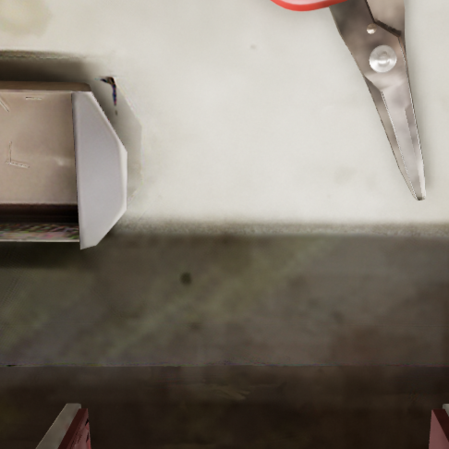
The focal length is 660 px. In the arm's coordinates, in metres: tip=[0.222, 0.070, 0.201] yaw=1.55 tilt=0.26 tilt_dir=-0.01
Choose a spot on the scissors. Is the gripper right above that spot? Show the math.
Scissors: at (383, 21)
Spot straight below the gripper: (260, 185)
Error right in the image ≈ 0.050 m
Error up in the image ≈ 0.071 m
Image right, in the arm's axes = (cos(yaw), sin(yaw)) = (cos(1.55), sin(1.55)) = (0.021, 1.000)
Image up, in the arm's axes = (-sin(yaw), cos(yaw)) = (-1.000, 0.021)
Move = error right · image right + error up · image up = 0.050 · (0.021, 1.000) + 0.071 · (-1.000, 0.021) = (-0.070, 0.051) m
Goal = tip + move = (0.222, 0.070) + (-0.070, 0.051) = (0.152, 0.121) m
Length of the move = √((-0.070)² + 0.051²) = 0.087 m
Lined up (within 0.02 m)? 0.087 ≥ 0.02, so no
